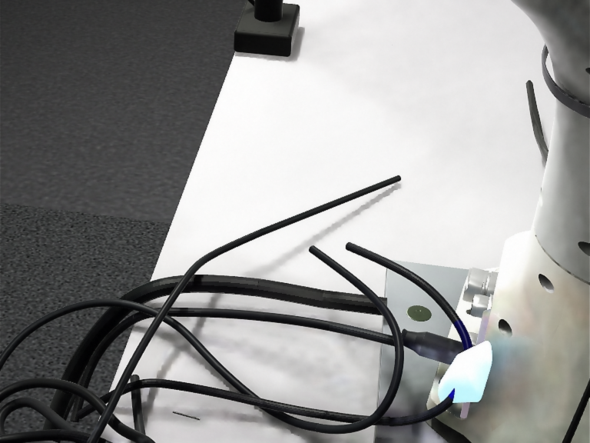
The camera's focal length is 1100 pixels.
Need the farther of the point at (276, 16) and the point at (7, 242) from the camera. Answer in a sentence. Between the point at (276, 16) and the point at (7, 242), the greater distance from the camera belongs to the point at (7, 242).
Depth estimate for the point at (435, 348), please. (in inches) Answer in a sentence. From the viewpoint of this photo, the point at (435, 348) is 26.9 inches away.
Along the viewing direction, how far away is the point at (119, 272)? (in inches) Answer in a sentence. Judging by eye, the point at (119, 272) is 82.0 inches from the camera.
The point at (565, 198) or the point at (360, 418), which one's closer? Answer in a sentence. Looking at the point at (360, 418) and the point at (565, 198), the camera sits closer to the point at (565, 198).
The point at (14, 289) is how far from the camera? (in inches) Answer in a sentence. From the lens, the point at (14, 289) is about 79.4 inches away.
